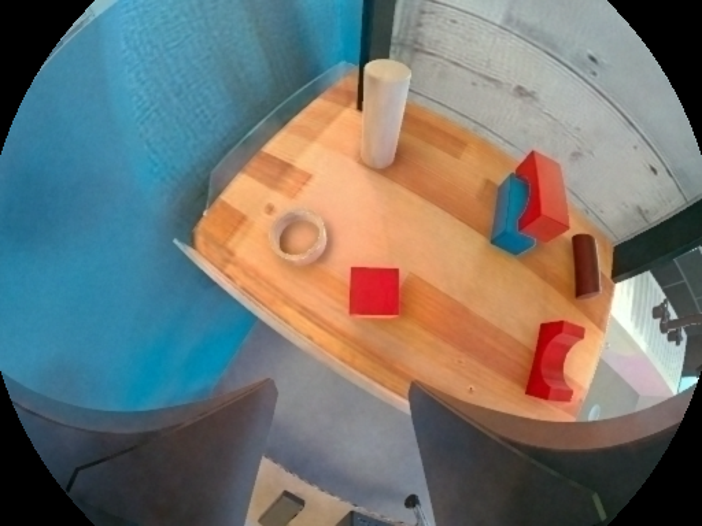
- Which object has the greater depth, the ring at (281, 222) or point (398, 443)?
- The farther one is point (398, 443).
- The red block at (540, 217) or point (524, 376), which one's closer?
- The closer one is the red block at (540, 217).
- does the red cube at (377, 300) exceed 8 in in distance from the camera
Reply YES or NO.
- NO.
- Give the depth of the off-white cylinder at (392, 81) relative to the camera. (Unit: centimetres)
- Estimated at 11.7 cm.
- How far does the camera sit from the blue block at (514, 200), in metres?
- Close to 0.163 m.
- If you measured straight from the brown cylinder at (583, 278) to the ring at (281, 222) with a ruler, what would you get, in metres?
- Around 0.259 m, point to point.
